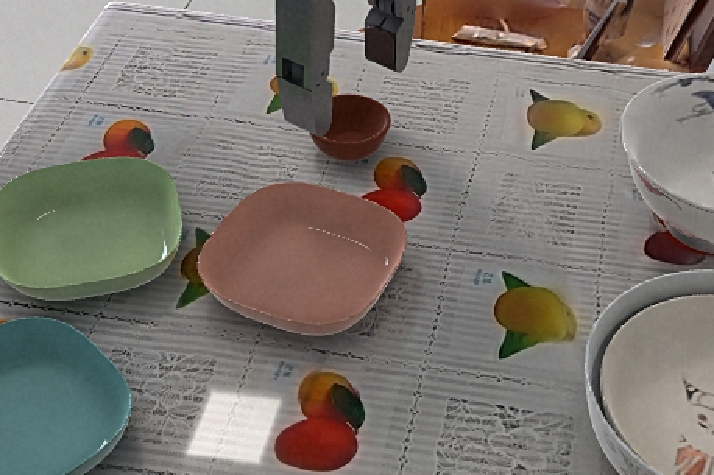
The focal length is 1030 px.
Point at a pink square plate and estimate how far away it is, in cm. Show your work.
Pixel: (337, 277)
Opposite edges: (217, 228), (386, 285)
Size in the image = √((386 − 217)² + (285 − 228)²) = 178 px
Physical size ≈ 14.0 cm
Depth = focal length × physical size / size in the image = 1030 × 14.0 / 178 = 81.0 cm
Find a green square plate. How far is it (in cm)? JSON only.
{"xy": [109, 251], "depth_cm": 81.8}
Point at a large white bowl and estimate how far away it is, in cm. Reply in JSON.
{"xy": [657, 288], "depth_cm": 72.6}
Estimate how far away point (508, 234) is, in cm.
85.4
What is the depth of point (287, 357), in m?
0.755
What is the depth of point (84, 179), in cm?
85.4
